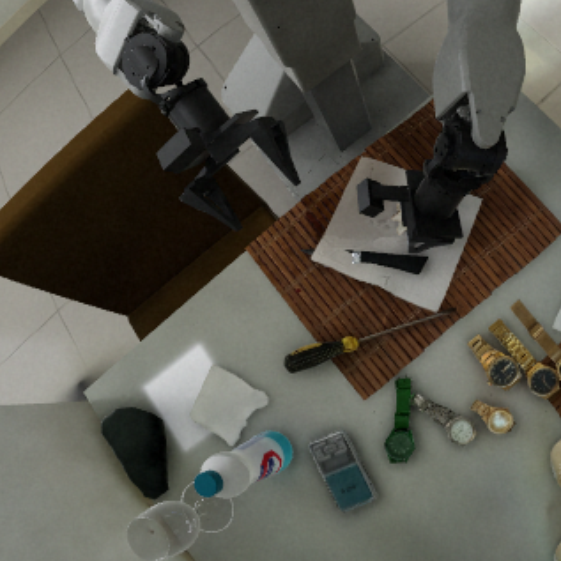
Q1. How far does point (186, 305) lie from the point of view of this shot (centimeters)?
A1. 90.4

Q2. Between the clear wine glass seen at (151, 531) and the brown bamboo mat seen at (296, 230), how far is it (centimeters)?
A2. 52.8

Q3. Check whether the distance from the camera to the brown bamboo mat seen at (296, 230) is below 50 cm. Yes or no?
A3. No.

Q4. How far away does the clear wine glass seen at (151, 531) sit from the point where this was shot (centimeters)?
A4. 73.0

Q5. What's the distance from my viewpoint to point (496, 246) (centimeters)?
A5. 76.7

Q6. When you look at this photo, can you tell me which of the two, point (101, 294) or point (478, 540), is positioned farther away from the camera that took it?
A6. point (101, 294)

